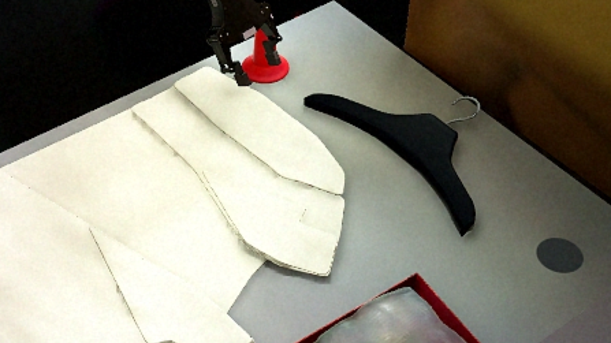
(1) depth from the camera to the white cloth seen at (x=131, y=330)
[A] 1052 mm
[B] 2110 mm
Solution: A
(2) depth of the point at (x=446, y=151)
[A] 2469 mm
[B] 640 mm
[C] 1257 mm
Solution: C
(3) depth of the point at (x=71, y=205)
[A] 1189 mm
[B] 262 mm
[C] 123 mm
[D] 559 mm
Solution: A
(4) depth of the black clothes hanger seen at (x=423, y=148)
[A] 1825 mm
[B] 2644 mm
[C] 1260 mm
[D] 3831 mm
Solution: C
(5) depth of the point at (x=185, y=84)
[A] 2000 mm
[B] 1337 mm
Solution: B
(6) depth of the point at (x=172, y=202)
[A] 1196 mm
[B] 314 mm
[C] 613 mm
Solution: A
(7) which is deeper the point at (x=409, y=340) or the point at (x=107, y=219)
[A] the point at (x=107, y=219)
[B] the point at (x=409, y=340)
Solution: A
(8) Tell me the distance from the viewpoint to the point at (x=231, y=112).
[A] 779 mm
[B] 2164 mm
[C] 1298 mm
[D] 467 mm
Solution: C
